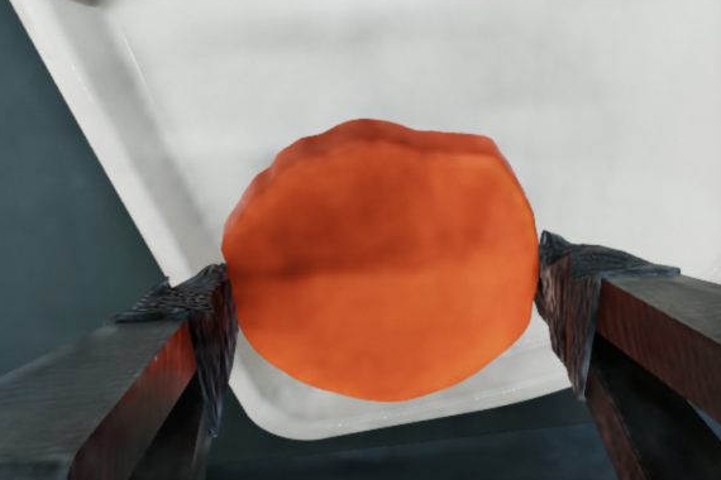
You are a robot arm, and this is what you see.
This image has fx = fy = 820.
Planning a pinch grasp on the orange disc at (406, 297): how wide is it in millimetres? Number only.
Answer:
55
